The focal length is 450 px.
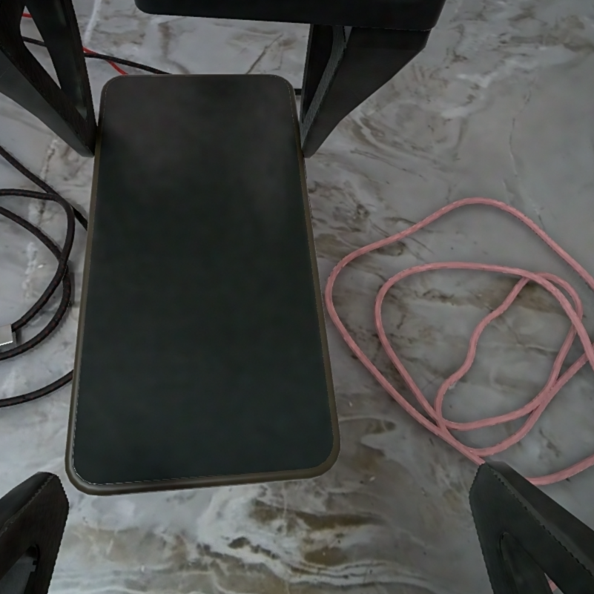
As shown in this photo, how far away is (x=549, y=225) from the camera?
0.314 metres

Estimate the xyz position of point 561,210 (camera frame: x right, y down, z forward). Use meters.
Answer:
(0.181, -0.058, 0.320)

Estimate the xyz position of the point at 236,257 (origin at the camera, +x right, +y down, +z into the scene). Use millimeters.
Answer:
(-20, -13, 148)

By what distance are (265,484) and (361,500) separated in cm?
5.0

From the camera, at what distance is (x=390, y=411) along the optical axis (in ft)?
0.817

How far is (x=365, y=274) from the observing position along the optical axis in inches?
11.28

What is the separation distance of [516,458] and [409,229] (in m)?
0.149

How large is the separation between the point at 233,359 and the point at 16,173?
262 mm

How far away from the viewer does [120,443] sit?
0.119m

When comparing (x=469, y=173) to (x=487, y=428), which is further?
(x=469, y=173)

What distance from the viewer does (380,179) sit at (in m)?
0.321

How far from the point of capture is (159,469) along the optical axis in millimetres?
117

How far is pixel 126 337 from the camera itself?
0.132 m

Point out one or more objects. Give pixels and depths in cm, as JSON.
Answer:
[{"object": "pink cable", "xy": [553, 385], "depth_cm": 26.0}, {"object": "phone", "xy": [210, 257], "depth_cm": 14.7}]

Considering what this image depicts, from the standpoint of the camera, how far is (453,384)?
0.849 feet

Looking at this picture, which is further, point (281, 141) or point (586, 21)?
point (586, 21)

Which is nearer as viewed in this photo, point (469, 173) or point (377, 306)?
point (377, 306)

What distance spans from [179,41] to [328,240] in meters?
0.218
